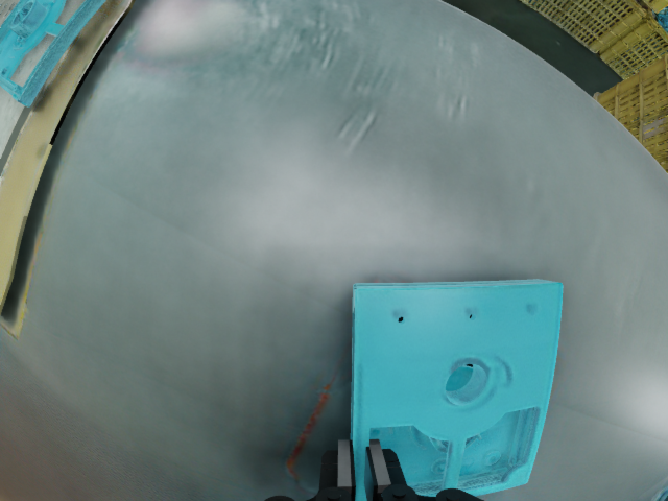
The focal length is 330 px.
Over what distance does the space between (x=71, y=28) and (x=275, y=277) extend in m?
0.19

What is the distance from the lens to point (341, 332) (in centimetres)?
14.6

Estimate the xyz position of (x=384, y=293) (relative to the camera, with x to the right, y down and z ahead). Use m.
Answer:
(0.020, 0.017, 0.126)

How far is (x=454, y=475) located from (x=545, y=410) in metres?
0.06

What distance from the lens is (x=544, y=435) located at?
147mm

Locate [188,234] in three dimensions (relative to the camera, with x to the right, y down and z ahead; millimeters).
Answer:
(-70, -8, 146)

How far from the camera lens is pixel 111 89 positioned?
0.14 meters

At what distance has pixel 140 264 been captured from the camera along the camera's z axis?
146mm

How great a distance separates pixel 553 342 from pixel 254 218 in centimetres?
15.2

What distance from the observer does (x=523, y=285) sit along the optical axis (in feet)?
0.41

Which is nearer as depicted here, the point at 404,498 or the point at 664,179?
the point at 404,498

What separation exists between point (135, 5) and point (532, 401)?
32.7 cm

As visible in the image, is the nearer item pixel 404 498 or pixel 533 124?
pixel 404 498

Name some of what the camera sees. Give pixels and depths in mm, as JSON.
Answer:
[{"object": "yellow crate", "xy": [615, 31], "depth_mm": 722}]

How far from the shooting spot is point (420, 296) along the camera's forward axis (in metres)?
0.13

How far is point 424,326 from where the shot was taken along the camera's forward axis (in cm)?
12.6

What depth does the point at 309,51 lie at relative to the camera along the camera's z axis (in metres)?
0.15

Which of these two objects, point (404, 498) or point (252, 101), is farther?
point (252, 101)
